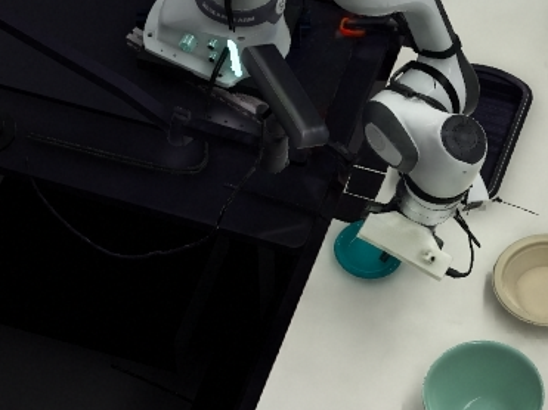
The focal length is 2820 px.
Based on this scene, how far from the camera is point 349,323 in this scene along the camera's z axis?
402.4cm

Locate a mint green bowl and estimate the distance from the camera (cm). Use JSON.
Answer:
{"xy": [482, 401], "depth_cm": 394.1}

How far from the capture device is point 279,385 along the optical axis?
156.18 inches

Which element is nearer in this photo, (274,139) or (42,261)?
(274,139)

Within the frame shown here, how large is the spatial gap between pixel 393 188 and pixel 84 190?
0.464 metres

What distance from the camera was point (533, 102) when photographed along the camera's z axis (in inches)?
167.19

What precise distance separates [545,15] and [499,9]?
0.071 m

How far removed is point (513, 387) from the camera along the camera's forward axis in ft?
12.852

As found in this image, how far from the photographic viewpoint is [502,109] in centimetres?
423.7

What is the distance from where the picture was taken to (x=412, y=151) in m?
3.805

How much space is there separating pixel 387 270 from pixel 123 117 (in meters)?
0.507

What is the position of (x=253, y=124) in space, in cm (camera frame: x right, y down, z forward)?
(-3.1, -12.2, 427.0)

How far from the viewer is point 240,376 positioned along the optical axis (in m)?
4.824

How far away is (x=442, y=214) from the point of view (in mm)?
3881

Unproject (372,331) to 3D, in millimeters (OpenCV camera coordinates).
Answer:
(141, 180, 4016)

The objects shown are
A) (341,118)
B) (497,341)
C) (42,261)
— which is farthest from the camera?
(42,261)

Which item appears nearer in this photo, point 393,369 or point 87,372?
point 393,369

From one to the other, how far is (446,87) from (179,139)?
0.372 m
